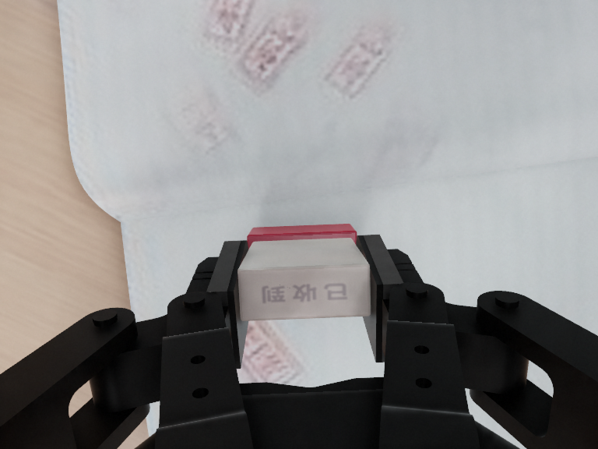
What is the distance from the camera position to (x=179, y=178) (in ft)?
0.630

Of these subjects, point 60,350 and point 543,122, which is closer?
point 60,350

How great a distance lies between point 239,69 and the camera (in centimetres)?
19.0

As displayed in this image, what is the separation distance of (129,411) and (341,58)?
0.139 metres

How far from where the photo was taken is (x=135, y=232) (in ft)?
0.658

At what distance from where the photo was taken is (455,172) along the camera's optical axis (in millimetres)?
198

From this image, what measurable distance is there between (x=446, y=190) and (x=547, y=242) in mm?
46

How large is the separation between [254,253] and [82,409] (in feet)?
0.200

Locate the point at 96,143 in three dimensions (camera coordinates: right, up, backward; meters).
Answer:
(-0.075, 0.030, -0.190)

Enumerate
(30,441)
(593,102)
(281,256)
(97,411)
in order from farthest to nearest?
(593,102) → (281,256) → (97,411) → (30,441)

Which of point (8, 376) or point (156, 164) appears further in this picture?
point (156, 164)

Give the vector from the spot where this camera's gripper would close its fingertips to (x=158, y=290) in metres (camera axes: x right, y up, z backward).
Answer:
(-0.057, -0.011, -0.048)

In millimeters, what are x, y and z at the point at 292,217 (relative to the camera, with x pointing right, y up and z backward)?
(-3, 3, -201)

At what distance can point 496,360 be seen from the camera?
0.355 ft

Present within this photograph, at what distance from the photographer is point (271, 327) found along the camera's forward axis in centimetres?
20.6

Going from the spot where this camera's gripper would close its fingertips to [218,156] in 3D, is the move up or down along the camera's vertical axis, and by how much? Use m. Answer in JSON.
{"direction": "up", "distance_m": 0.041}

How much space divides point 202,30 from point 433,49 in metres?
0.086

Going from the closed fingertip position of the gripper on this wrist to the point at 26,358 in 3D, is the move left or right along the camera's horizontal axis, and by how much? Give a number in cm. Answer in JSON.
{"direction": "left", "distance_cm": 5.3}

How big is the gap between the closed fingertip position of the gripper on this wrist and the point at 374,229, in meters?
0.057

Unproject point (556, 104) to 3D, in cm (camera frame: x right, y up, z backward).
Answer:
(9.6, 4.5, -18.9)

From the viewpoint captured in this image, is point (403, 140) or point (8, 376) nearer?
point (8, 376)

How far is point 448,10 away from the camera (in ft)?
0.619

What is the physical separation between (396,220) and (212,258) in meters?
0.082

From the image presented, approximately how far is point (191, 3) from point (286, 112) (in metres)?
0.053

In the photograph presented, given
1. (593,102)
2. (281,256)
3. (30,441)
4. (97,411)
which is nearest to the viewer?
(30,441)

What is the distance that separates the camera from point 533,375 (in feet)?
0.693

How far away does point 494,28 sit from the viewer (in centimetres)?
18.8
